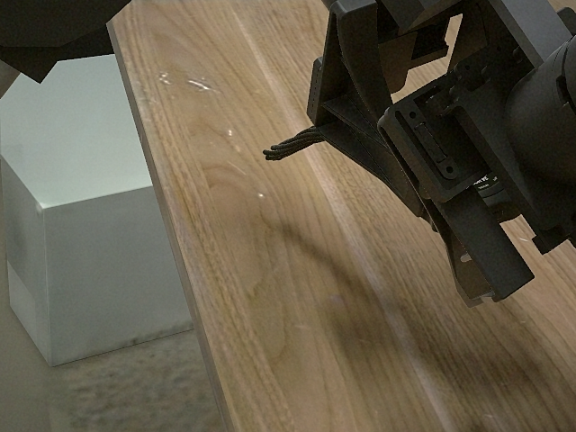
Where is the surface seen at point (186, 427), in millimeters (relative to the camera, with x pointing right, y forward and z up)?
(-157, 1948, -328)

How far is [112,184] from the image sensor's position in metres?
1.959

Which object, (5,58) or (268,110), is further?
(268,110)

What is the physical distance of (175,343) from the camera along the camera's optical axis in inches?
83.76

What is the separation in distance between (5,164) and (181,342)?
42.1cm

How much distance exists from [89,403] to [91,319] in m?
0.141

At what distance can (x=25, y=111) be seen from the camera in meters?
2.154

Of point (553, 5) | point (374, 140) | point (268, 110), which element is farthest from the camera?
point (553, 5)

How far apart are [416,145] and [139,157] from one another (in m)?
1.503

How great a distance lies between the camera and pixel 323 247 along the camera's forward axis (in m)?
0.804

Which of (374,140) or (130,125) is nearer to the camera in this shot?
(374,140)

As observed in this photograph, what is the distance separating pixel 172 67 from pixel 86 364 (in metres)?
1.131

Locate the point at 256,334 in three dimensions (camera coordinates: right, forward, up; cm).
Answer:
(-1.8, 72.1, -6.8)

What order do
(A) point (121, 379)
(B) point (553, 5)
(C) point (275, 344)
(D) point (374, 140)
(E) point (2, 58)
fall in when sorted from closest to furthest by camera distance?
1. (E) point (2, 58)
2. (D) point (374, 140)
3. (C) point (275, 344)
4. (B) point (553, 5)
5. (A) point (121, 379)

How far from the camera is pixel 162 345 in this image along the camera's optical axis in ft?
6.959

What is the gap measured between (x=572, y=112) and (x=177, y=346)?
1657mm

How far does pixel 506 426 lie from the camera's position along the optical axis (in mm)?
666

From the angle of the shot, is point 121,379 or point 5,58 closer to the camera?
point 5,58

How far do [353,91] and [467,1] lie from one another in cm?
7.8

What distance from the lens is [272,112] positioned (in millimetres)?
964

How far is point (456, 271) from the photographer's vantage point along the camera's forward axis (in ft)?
2.069

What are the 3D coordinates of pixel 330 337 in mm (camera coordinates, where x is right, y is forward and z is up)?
(25, 723, -70)

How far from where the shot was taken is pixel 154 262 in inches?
80.57
